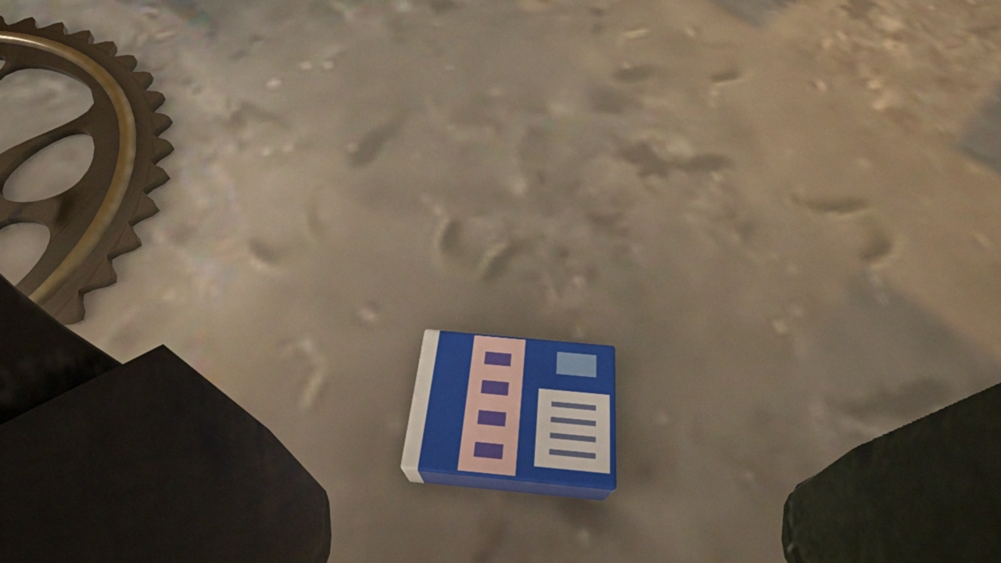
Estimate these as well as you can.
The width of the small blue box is 5.5 cm.
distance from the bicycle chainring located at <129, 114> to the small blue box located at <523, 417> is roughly 19.9 cm
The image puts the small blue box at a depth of 15.2 cm.
